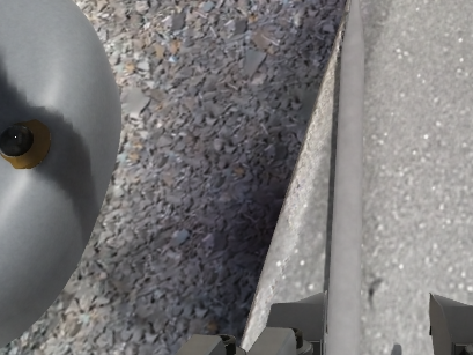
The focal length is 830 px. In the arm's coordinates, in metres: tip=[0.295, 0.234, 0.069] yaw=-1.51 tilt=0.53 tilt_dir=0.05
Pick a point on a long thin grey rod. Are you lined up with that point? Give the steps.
Long thin grey rod: at (342, 332)
Going straight down, the gripper lands at: (372, 319)
Offset right in the picture ≈ -0.008 m
Offset up in the picture ≈ -0.006 m
Picture right, in the arm's axes = (cos(yaw), sin(yaw)) = (cos(-1.51), sin(-1.51)) = (0.061, -0.998)
Picture up, in the arm's axes = (-sin(yaw), cos(yaw)) = (0.998, 0.061)
Move = offset right · picture right + offset up · picture up = -0.008 · (0.061, -0.998) + (-0.006) · (0.998, 0.061) = (-0.006, 0.008) m
Target = tip + move = (0.295, 0.234) + (-0.006, 0.008) = (0.289, 0.242) m
Distance to move = √((-0.006)² + 0.008²) = 0.010 m
Lined up (within 0.02 m)? 0.010 < 0.02, so yes
